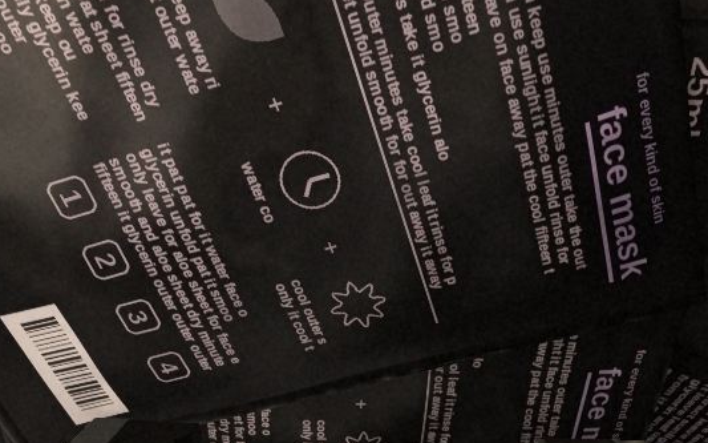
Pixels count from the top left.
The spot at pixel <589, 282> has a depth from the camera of 5.4 in.
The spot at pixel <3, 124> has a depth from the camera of 4.6 in.
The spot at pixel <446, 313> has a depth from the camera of 5.5 in.
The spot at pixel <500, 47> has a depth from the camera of 4.4 in.
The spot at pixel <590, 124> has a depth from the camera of 4.7 in.
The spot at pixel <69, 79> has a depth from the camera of 4.4 in.
